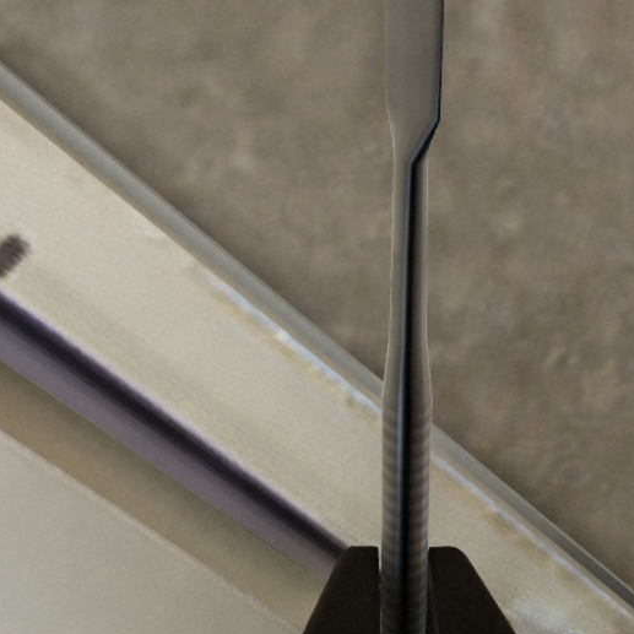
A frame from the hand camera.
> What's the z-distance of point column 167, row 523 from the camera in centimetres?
15.2
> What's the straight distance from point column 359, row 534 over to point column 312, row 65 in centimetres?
7.1
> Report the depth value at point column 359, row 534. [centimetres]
16.9
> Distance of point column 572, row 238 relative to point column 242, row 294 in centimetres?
4.7
